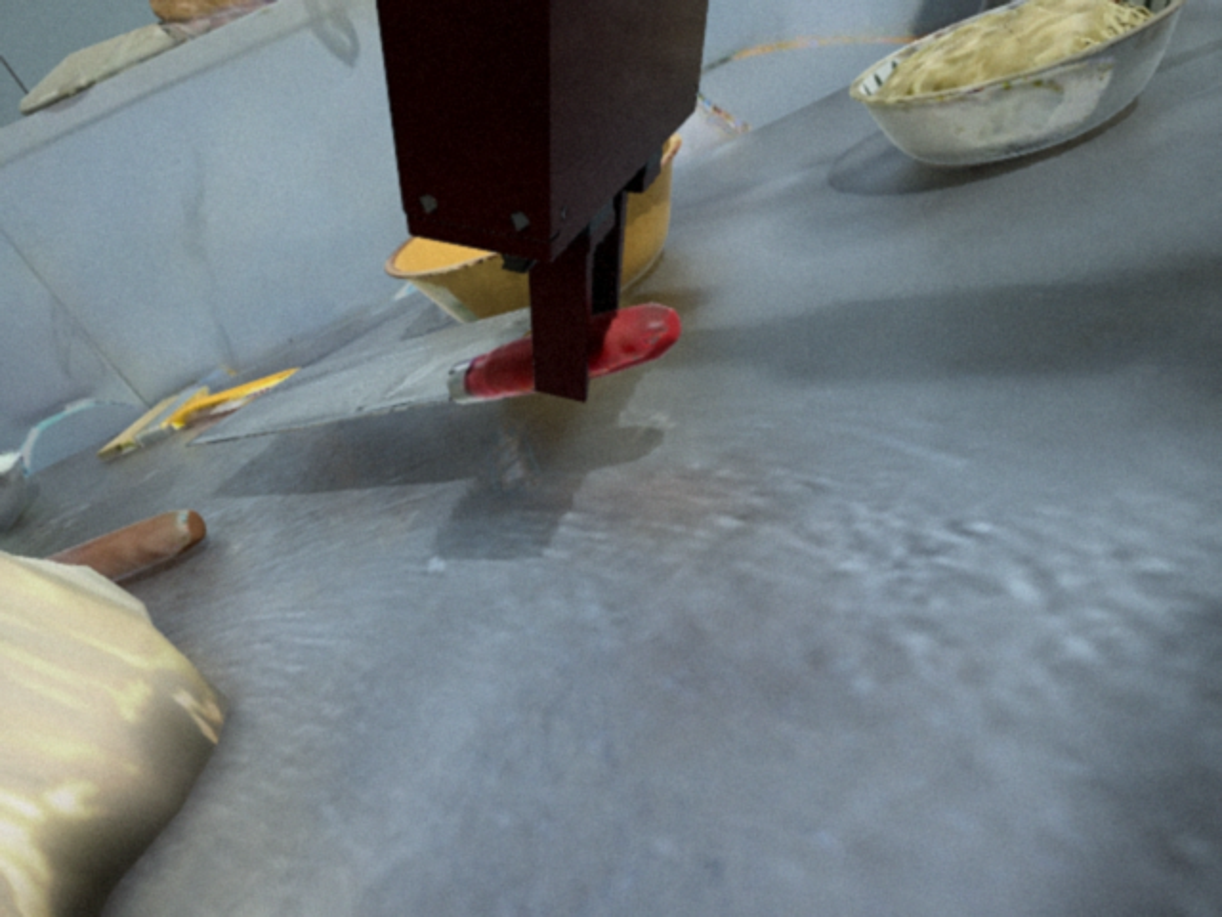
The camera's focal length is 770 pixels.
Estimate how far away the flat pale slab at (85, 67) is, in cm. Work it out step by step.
Actual span ≈ 13.2 cm
Edge pixels: (24, 96), (171, 28)
Span in the image = √((171 − 24)² + (96 − 28)²) = 162 px
Depth = focal length × actual span ÷ span in the image = 770 × 13.2 ÷ 162 = 62.7 cm
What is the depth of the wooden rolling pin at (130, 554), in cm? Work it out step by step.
Actual span ≈ 2.6 cm
Edge pixels: (120, 529), (137, 572)
Span in the image = √((137 − 120)² + (572 − 529)²) = 46 px
Depth = focal length × actual span ÷ span in the image = 770 × 2.6 ÷ 46 = 43.5 cm
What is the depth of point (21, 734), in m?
0.24
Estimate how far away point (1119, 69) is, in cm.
39.7
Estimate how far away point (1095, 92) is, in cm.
40.3
